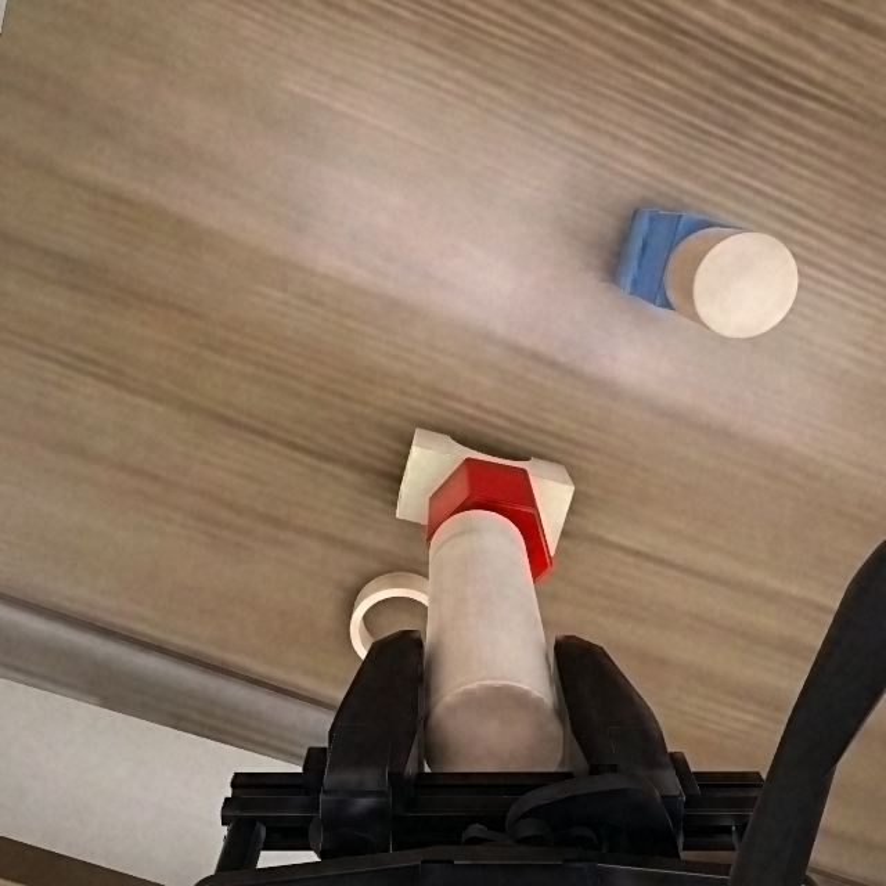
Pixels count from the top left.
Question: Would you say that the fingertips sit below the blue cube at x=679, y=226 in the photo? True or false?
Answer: True.

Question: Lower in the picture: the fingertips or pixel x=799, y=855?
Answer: Pixel x=799, y=855 is lower in the picture.

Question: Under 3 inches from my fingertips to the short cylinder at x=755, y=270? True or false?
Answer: False

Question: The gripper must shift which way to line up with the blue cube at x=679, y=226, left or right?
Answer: Right, judging by the image.

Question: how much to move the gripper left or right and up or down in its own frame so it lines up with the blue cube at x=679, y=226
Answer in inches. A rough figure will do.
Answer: It's 2 inches right and 4 inches up.

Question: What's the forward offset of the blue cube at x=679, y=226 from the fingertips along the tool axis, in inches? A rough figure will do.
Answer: 3 inches or so.

